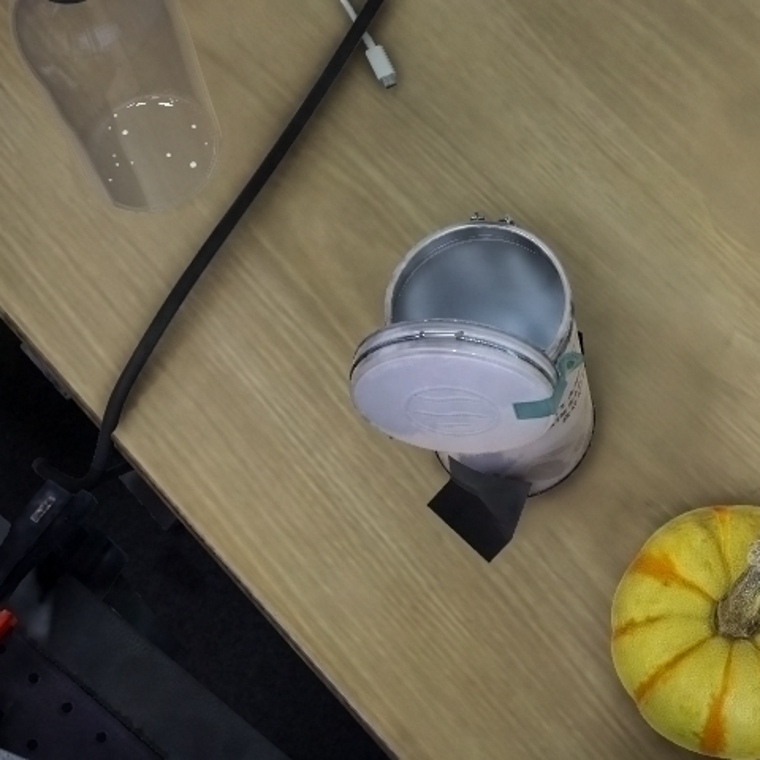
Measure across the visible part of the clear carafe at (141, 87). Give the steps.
Physical span ≈ 8.5 cm
Edges: (50, 118), (201, 68)
Span in the image = √((201 − 50)² + (118 − 68)²) = 159 px
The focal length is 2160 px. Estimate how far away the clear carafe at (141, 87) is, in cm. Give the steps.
Depth = focal length × physical span / span in the image = 2160 × 8.5 / 159 = 115.5 cm
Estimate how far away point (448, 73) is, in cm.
127.0
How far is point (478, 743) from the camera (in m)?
1.098
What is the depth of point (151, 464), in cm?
118.0
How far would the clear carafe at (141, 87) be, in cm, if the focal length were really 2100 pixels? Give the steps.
Depth = focal length × physical span / span in the image = 2100 × 8.5 / 159 = 112.3 cm
